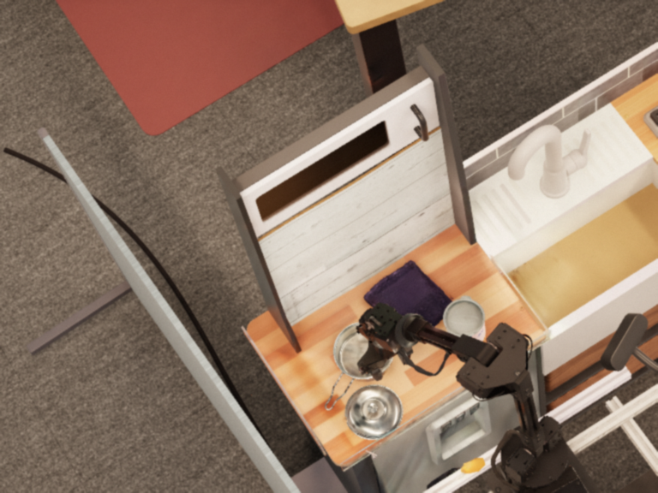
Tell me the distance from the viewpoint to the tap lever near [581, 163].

About 3.38 metres.

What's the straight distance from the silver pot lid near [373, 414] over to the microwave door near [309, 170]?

roughly 0.48 metres

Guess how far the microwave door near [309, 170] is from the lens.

It's about 3.00 metres away.

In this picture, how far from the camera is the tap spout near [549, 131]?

Roughly 3.23 metres.

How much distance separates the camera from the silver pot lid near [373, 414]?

3.29 metres from the camera.

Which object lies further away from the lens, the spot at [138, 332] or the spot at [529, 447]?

That's the spot at [138, 332].

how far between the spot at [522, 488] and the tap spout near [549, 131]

It comes to 0.54 metres.

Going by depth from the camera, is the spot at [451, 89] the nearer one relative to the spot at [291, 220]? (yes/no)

No

